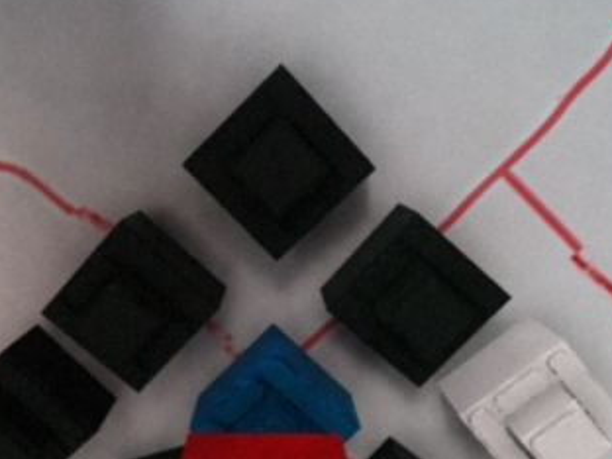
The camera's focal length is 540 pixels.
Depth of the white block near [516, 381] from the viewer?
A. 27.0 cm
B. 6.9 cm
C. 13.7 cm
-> C
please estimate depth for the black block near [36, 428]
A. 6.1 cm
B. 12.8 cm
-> B
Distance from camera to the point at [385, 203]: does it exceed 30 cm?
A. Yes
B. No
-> B
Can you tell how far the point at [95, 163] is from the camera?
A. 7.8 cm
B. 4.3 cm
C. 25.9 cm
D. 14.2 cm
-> D
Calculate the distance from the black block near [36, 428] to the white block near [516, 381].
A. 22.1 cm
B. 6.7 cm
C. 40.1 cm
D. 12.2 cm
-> D
